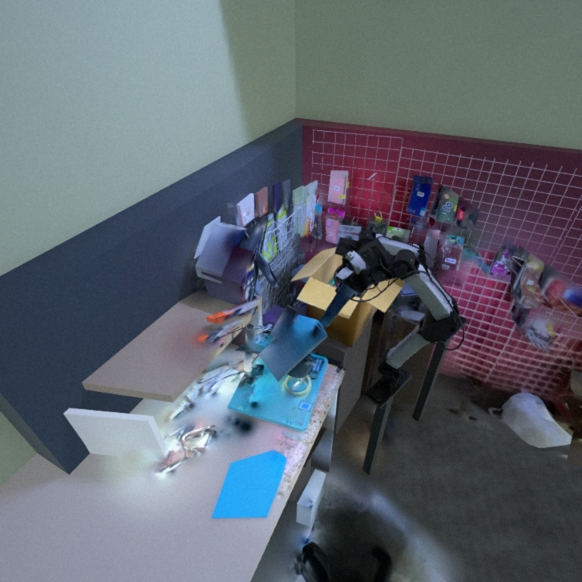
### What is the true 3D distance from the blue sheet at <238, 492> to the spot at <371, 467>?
1.01 meters.

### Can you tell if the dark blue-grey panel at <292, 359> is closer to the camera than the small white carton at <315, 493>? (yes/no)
Yes.

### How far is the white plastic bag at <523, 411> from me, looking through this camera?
2.09 meters.

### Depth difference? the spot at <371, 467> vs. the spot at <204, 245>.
0.58 meters.

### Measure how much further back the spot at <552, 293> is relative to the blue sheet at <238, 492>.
0.71 meters.

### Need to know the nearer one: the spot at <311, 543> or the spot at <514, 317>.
The spot at <311, 543>.

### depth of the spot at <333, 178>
1.86 meters.

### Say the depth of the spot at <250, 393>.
1.27 meters.

